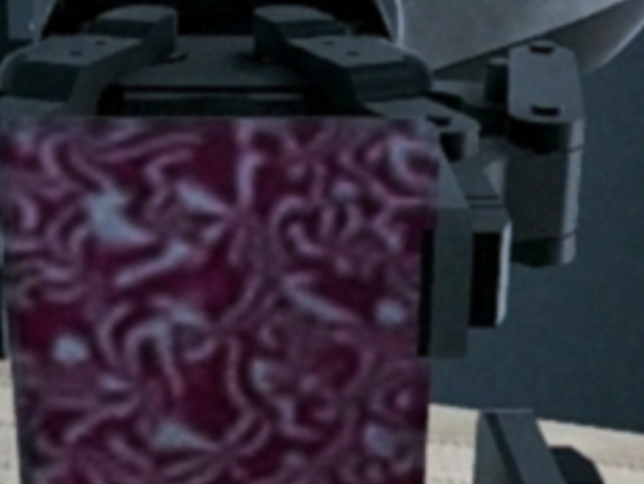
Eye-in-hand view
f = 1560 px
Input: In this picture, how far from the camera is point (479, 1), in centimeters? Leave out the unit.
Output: 42.6
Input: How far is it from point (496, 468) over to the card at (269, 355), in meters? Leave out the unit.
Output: 0.034
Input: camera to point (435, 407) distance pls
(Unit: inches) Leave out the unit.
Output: 47.9
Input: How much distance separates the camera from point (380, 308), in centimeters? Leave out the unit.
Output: 21.0
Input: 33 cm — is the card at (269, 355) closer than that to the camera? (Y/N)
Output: Y
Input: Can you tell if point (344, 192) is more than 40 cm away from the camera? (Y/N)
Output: N
